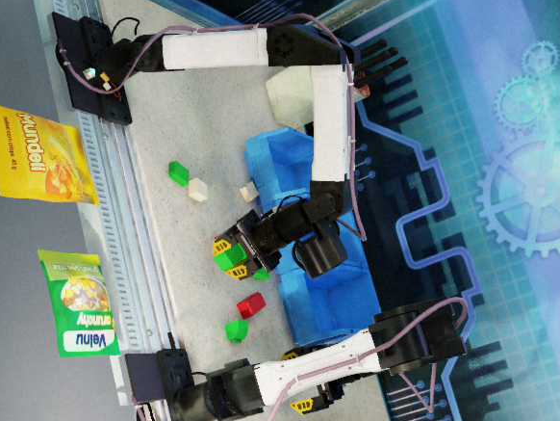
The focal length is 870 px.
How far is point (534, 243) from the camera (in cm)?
190.8
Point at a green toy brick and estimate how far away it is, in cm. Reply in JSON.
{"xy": [235, 253], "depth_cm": 152.4}
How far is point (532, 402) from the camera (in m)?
1.883
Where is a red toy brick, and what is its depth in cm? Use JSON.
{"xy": [249, 308], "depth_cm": 163.6}
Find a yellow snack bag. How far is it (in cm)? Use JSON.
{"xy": [53, 165], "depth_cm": 129.4}
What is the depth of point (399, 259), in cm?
207.0
